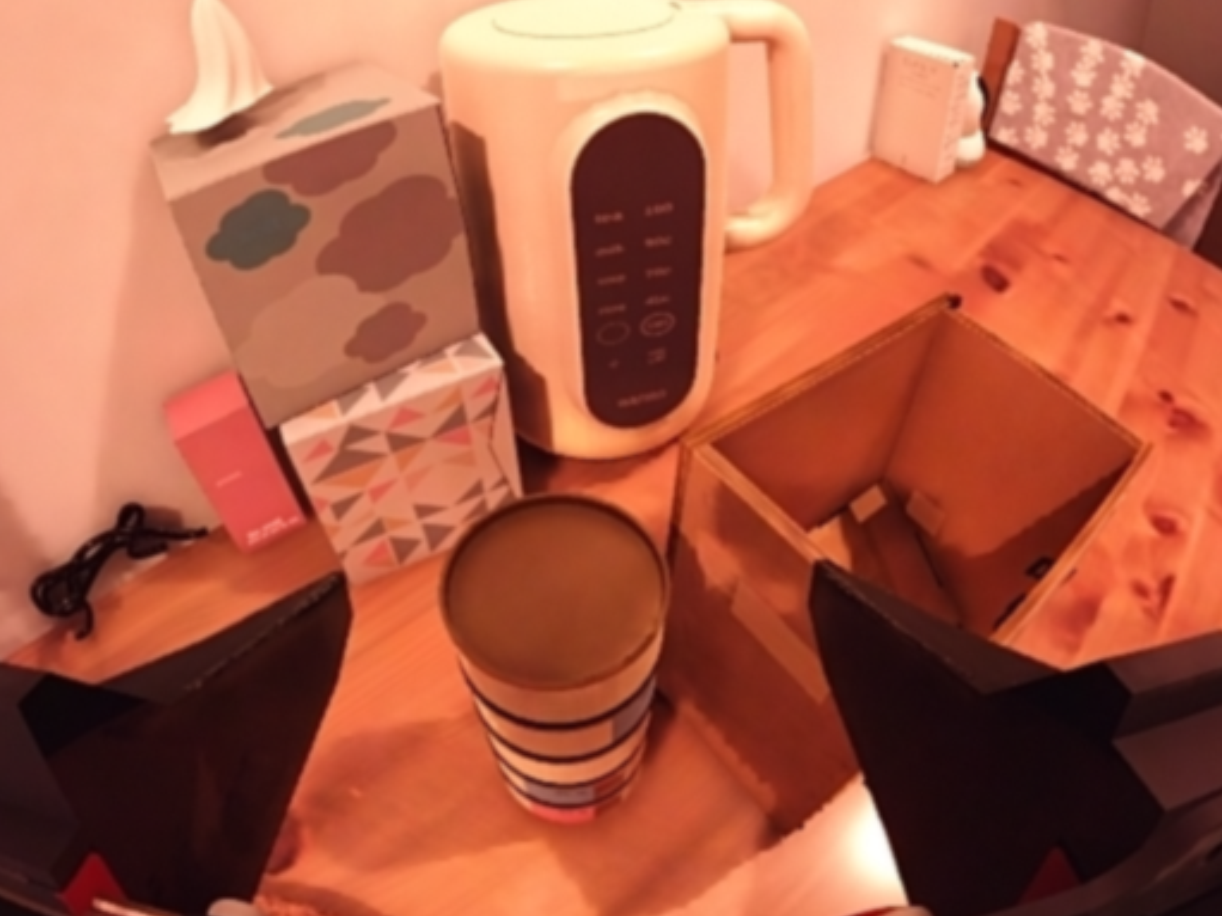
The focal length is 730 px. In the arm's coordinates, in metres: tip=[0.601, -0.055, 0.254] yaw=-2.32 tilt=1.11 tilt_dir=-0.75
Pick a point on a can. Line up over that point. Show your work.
Can: at (553, 599)
Spot straight below the gripper: (593, 843)
Error right in the image ~ -0.010 m
Error up in the image ~ 0.039 m
Image right, in the arm's axes = (cos(yaw), sin(yaw)) = (cos(-2.32), sin(-2.32)) = (-0.681, -0.732)
Image up, in the arm's axes = (-sin(yaw), cos(yaw)) = (0.732, -0.681)
Move = error right * image right + error up * image up = -0.010 * (-0.681, -0.732) + 0.039 * (0.732, -0.681) = (0.035, -0.019) m
Target = tip + move = (0.601, -0.055) + (0.035, -0.019) = (0.636, -0.074) m
Distance to move = sqrt(0.035**2 + (-0.019)**2) = 0.040 m
Already lined up (within 0.02 m)? 0.040 >= 0.02, so no
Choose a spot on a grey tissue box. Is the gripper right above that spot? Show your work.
Grey tissue box: at (328, 240)
Spot straight below the gripper: (593, 843)
Error right in the image ~ -0.102 m
Error up in the image ~ 0.182 m
Image right, in the arm's axes = (cos(yaw), sin(yaw)) = (cos(-2.32), sin(-2.32)) = (-0.681, -0.732)
Image up, in the arm's axes = (-sin(yaw), cos(yaw)) = (0.732, -0.681)
Move = error right * image right + error up * image up = -0.102 * (-0.681, -0.732) + 0.182 * (0.732, -0.681) = (0.203, -0.049) m
Target = tip + move = (0.601, -0.055) + (0.203, -0.049) = (0.804, -0.104) m
Distance to move = sqrt(0.203**2 + (-0.049)**2) = 0.209 m
Lined up (within 0.02 m)? 0.209 >= 0.02, so no
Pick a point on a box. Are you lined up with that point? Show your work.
Box: at (218, 422)
Spot straight below the gripper: (593, 843)
Error right in the image ~ -0.192 m
Error up in the image ~ 0.177 m
Image right, in the arm's axes = (cos(yaw), sin(yaw)) = (cos(-2.32), sin(-2.32)) = (-0.681, -0.732)
Image up, in the arm's axes = (-sin(yaw), cos(yaw)) = (0.732, -0.681)
Move = error right * image right + error up * image up = -0.192 * (-0.681, -0.732) + 0.177 * (0.732, -0.681) = (0.260, 0.020) m
Target = tip + move = (0.601, -0.055) + (0.260, 0.020) = (0.861, -0.035) m
Distance to move = sqrt(0.260**2 + 0.020**2) = 0.261 m
Lined up (within 0.02 m)? 0.261 >= 0.02, so no
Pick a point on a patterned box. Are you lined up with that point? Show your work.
Patterned box: at (364, 462)
Spot straight below the gripper: (593, 843)
Error right in the image ~ -0.108 m
Error up in the image ~ 0.157 m
Image right, in the arm's axes = (cos(yaw), sin(yaw)) = (cos(-2.32), sin(-2.32)) = (-0.681, -0.732)
Image up, in the arm's axes = (-sin(yaw), cos(yaw)) = (0.732, -0.681)
Move = error right * image right + error up * image up = -0.108 * (-0.681, -0.732) + 0.157 * (0.732, -0.681) = (0.188, -0.028) m
Target = tip + move = (0.601, -0.055) + (0.188, -0.028) = (0.789, -0.083) m
Distance to move = sqrt(0.188**2 + (-0.028)**2) = 0.190 m
Lined up (within 0.02 m)? 0.190 >= 0.02, so no
